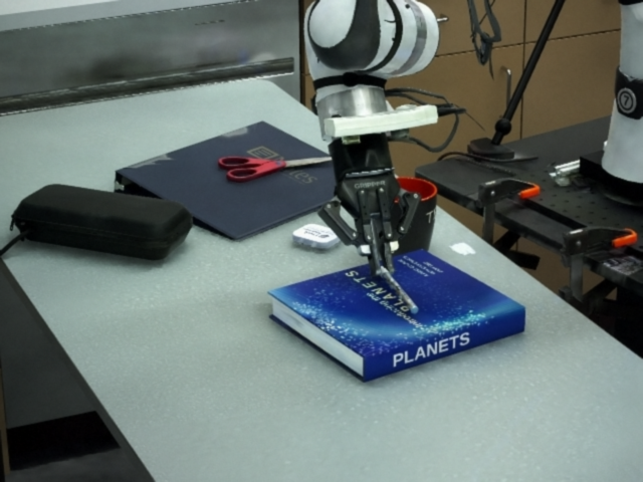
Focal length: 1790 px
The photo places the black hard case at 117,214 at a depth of 7.8 ft.
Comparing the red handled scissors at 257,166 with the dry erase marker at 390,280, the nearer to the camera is the dry erase marker.
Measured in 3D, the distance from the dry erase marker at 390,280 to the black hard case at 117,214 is 1.4 ft.
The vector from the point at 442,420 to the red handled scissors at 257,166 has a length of 2.4 ft.
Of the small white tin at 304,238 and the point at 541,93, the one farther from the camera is the point at 541,93.
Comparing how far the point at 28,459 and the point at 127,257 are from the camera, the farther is the point at 28,459.
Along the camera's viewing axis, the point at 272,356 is 6.9 ft out.
